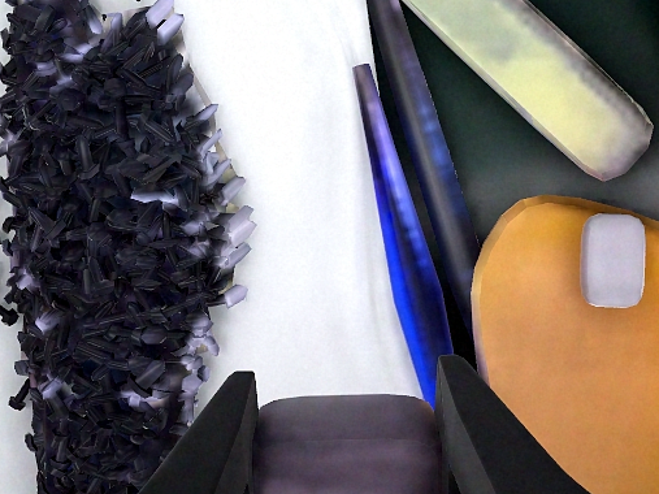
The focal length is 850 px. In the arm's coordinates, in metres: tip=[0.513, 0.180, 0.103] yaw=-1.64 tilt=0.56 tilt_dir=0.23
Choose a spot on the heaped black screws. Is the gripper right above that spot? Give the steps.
Heaped black screws: pixel (24, 228)
Spot straight below the gripper: (406, 312)
Offset right in the image ≈ -0.095 m
Offset up in the image ≈ 0.021 m
Image right, in the arm's axes = (cos(yaw), sin(yaw)) = (cos(-1.64), sin(-1.64)) = (-0.069, -0.998)
Image up, in the arm's axes = (-sin(yaw), cos(yaw)) = (0.998, -0.069)
Move = offset right · image right + offset up · image up = -0.095 · (-0.069, -0.998) + 0.021 · (0.998, -0.069) = (0.028, 0.093) m
Target = tip + move = (0.513, 0.180) + (0.028, 0.093) = (0.541, 0.273) m
Distance to move = √(0.028² + 0.093²) = 0.097 m
Lined up (within 0.02 m)? 0.097 ≥ 0.02, so no
